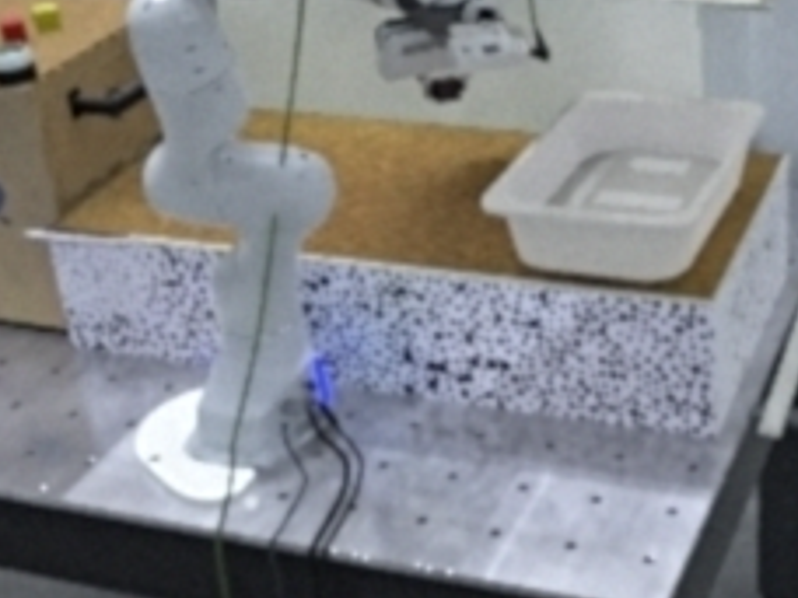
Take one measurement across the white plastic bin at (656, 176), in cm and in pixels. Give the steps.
Physical size: about 31.1 cm
Opposite edges: (501, 175), (730, 193)
Size in the image = sqrt((730 - 501)^2 + (193 - 175)^2) = 230 px
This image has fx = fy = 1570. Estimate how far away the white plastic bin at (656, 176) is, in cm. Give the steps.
Depth = focal length * physical size / size in the image = 1570 * 31.1 / 230 = 212.3 cm
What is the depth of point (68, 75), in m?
2.331
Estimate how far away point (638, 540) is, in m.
1.863
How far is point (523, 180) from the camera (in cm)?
212.1
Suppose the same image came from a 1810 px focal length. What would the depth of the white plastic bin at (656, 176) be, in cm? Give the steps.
Depth = focal length * physical size / size in the image = 1810 * 31.1 / 230 = 244.7 cm
